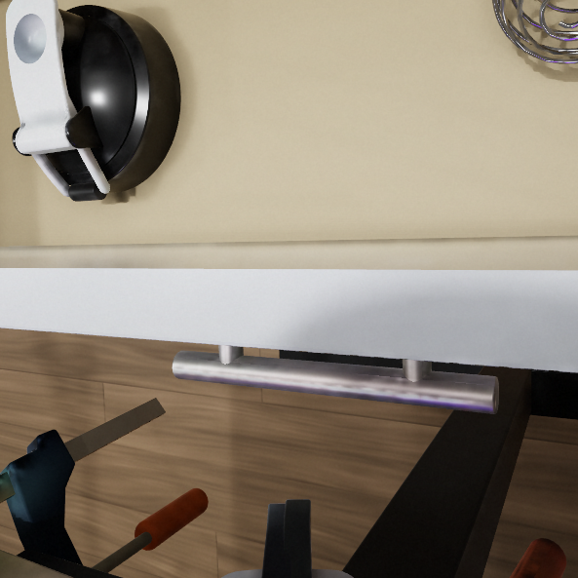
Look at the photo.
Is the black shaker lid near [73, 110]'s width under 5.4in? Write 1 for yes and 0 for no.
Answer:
1
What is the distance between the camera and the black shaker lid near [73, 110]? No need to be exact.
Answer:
The camera sees the black shaker lid near [73, 110] at a depth of 11in.
